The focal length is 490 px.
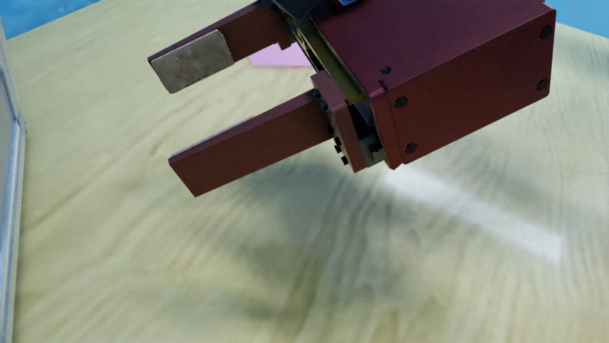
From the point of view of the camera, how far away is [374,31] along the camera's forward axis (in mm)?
198

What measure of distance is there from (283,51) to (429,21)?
304 mm

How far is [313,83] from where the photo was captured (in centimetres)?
19.5

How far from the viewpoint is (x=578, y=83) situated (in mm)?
546

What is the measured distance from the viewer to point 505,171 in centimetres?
39.7

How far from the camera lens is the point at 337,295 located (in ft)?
0.918

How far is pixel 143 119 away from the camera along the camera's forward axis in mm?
368

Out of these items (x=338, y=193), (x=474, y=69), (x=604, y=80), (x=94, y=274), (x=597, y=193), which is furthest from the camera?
(x=604, y=80)

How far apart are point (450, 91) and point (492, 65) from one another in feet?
0.058

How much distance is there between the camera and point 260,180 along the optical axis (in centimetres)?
34.1

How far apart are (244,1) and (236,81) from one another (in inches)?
6.79

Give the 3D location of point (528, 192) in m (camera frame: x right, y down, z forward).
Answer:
(0.173, 0.016, 0.382)

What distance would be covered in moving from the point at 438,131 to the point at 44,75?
32.7 centimetres

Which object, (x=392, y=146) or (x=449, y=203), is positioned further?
(x=449, y=203)

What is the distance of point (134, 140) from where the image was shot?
1.147 ft

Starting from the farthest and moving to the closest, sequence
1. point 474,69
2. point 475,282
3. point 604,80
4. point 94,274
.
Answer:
point 604,80
point 475,282
point 94,274
point 474,69

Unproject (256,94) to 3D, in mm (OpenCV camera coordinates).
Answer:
(-41, -66, 420)

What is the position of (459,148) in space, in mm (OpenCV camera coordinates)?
(129, -19, 411)

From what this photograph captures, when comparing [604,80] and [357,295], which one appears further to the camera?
[604,80]

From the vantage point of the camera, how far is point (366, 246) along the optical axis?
12.24 inches

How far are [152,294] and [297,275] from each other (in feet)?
0.262

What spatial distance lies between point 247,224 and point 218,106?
12.8 cm

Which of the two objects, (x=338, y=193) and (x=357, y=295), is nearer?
(x=357, y=295)
